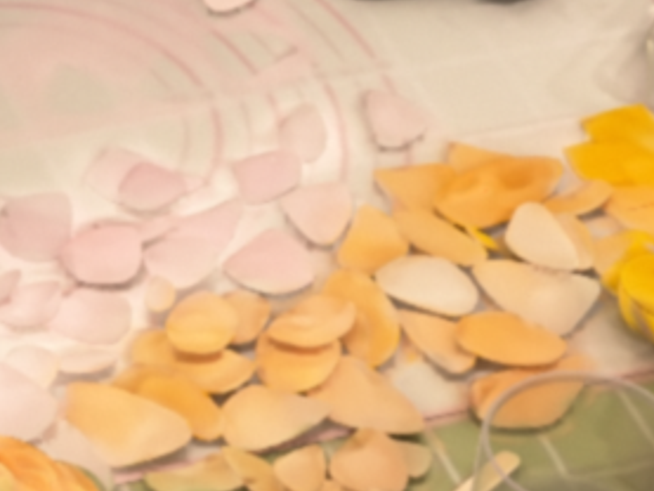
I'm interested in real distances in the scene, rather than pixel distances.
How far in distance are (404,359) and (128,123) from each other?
16.7 cm

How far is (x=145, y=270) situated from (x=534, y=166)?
0.563 ft

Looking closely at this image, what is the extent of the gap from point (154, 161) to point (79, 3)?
0.101m

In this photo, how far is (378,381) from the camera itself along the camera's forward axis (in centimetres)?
184.4

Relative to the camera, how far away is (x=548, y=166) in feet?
6.409

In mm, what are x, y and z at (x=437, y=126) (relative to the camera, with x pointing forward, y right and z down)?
(1970, 45, -48)

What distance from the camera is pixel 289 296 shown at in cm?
188.3

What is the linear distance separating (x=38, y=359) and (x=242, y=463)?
0.090 metres

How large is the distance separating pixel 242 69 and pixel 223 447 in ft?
0.752

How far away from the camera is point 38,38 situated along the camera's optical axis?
1983mm

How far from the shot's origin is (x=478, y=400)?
6.057ft

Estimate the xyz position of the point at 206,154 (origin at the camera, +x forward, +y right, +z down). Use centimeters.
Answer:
(194.1, -4.8, -3.6)

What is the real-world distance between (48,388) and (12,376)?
1.5 cm

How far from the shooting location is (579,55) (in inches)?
79.33

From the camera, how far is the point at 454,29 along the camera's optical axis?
2.019 m

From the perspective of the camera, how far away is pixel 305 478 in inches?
70.83

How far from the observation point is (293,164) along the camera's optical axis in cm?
193.7

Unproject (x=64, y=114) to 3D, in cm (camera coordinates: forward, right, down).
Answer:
(194.9, -10.4, -5.2)
